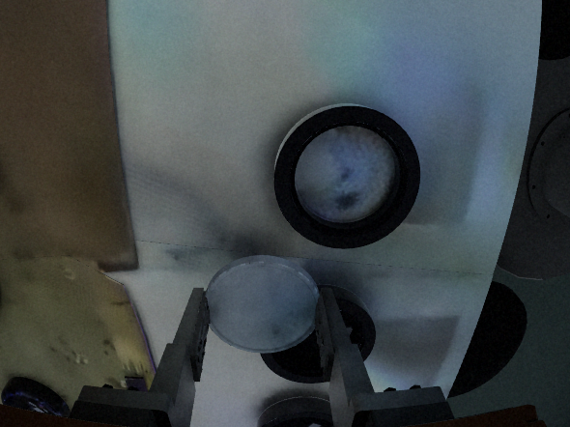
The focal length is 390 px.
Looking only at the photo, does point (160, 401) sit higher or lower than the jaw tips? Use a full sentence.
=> In the photo, point (160, 401) appears lower than the jaw tips.
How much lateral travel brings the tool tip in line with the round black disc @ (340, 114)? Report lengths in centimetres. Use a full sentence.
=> The side-to-side move that centers the gripper on the round black disc @ (340, 114) is 3.1 centimetres right.
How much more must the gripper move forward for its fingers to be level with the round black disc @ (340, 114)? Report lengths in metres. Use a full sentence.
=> In the gripper's forward direction, the gap from the tips to the round black disc @ (340, 114) measures 0.019 metres.
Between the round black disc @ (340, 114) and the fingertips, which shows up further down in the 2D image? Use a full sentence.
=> The fingertips are further down in the 2D image.
